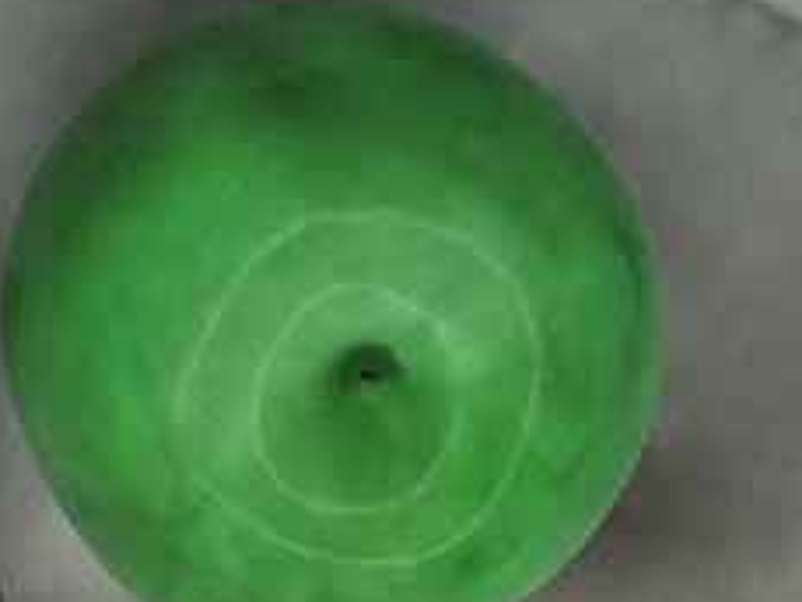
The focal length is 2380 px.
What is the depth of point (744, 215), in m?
0.323
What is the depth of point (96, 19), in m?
0.313
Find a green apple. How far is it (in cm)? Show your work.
Location: (425, 306)
Edge pixels: (0, 322), (665, 322)
Apparent span = 665 - 0 = 665 px
Actual span ≈ 7.5 cm
Depth = focal length * actual span / apparent span = 2380 * 7.5 / 665 = 26.8 cm
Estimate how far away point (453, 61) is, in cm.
26.0
